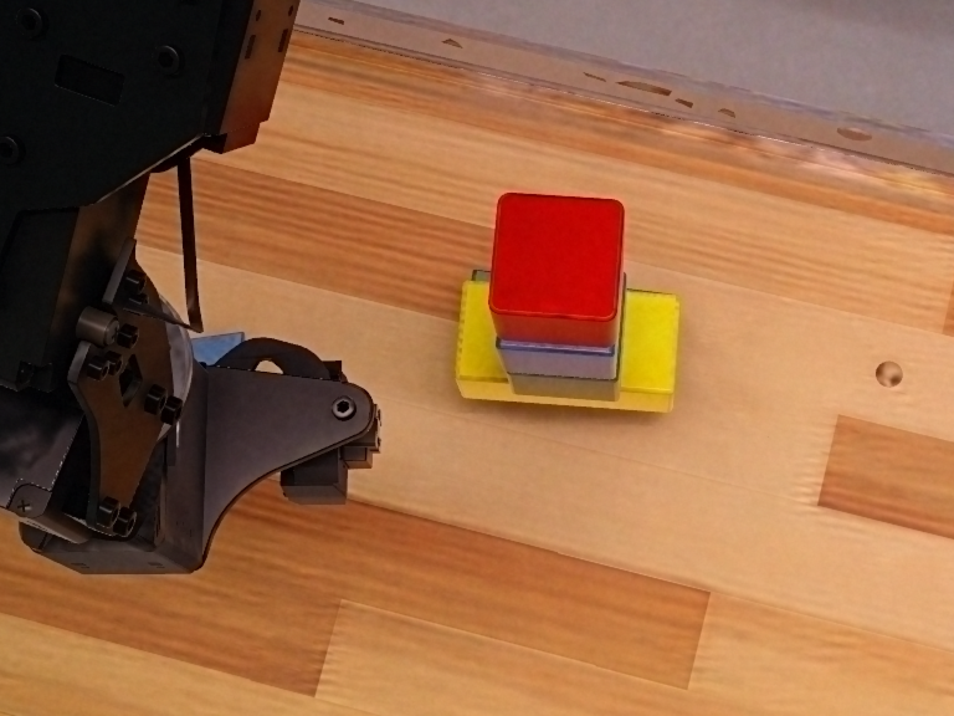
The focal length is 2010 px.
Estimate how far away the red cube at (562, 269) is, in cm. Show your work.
Actual span: about 3.0 cm
Edges: (492, 265), (622, 274)
Span in the image = sqrt((622 - 492)^2 + (274 - 265)^2) = 130 px
Depth = focal length * actual span / span in the image = 2010 * 3.0 / 130 = 46.4 cm
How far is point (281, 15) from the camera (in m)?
0.32
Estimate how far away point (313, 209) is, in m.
0.62
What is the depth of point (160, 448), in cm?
40.0
